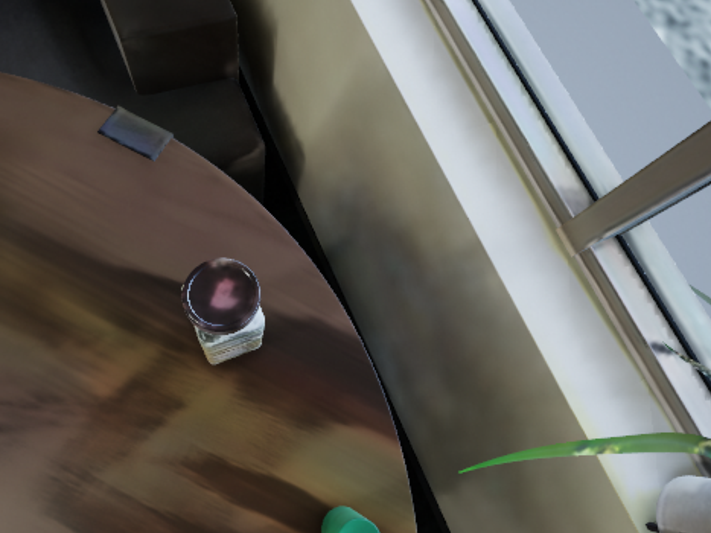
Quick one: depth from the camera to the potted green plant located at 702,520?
The potted green plant located at 702,520 lies at roughly 0.527 m from the camera.

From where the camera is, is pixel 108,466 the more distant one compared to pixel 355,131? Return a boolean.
false

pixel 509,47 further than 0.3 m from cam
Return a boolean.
true

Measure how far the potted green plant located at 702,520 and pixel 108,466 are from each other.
The actual distance between the potted green plant located at 702,520 and pixel 108,466 is close to 0.562 m.

